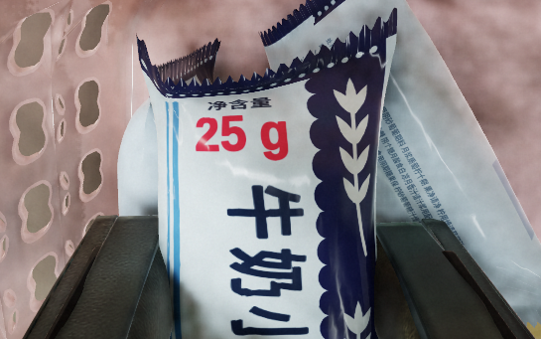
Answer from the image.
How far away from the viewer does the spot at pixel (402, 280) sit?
0.087 metres
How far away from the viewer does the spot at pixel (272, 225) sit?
0.091 metres
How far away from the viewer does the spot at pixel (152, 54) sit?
0.154 metres
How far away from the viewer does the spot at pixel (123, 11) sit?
0.142 metres
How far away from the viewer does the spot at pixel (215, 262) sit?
0.093 metres
